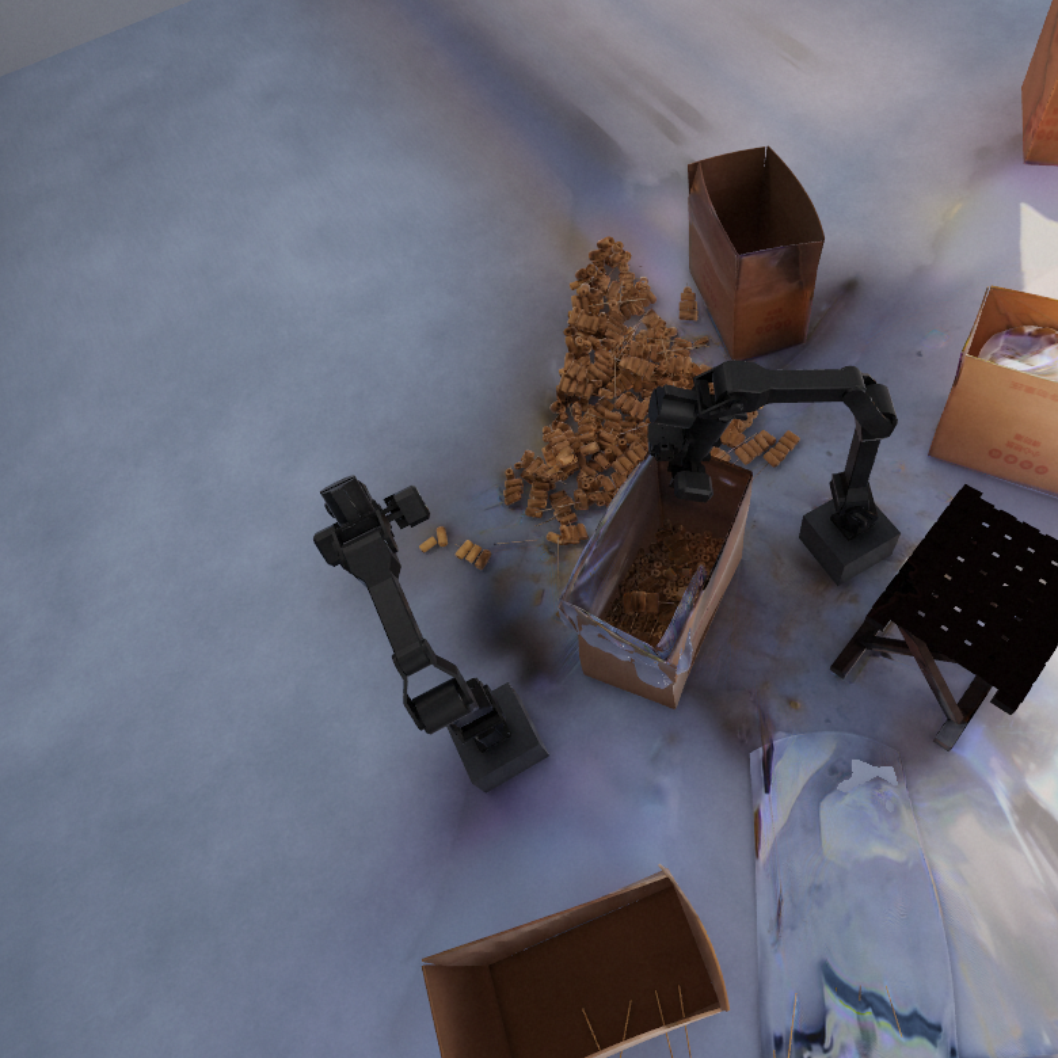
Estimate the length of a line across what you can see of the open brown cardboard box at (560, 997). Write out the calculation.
Real span: about 39.8 cm
Edges: (439, 1046), (709, 938)
Span in pixels = sqrt((709 - 439)^2 + (1046 - 938)^2) = 291 px
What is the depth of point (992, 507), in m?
1.301
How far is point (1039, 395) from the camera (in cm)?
143.0
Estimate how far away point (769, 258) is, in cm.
164.3
